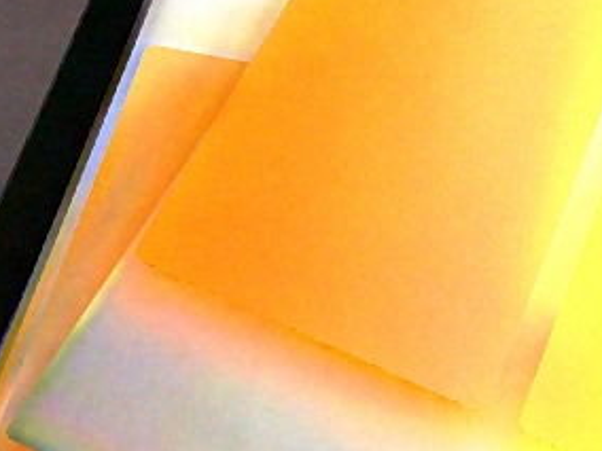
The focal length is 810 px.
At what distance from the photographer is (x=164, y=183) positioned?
0.106 m

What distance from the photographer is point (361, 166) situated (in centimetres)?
9.9

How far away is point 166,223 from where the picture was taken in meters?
0.100

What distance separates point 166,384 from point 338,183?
3.0 centimetres

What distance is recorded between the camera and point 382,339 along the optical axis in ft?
0.296

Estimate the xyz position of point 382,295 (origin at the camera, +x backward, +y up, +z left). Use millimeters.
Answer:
(-92, -8, -9)

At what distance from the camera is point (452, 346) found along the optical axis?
89mm

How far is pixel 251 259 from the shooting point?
0.316 feet

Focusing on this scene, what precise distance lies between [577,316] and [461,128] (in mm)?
27

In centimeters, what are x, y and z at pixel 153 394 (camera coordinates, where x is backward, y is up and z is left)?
(-9.3, -1.8, 1.6)

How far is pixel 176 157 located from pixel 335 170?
2.2 centimetres

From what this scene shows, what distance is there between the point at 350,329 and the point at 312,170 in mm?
21

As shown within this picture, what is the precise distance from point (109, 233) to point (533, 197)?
0.171 ft

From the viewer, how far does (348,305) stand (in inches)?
3.63

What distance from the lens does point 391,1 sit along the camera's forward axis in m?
0.108

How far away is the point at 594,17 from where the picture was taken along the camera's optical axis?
0.336 ft

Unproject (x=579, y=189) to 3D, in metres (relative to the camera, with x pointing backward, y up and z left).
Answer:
(-0.095, 0.004, -0.034)

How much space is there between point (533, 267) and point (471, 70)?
0.028m
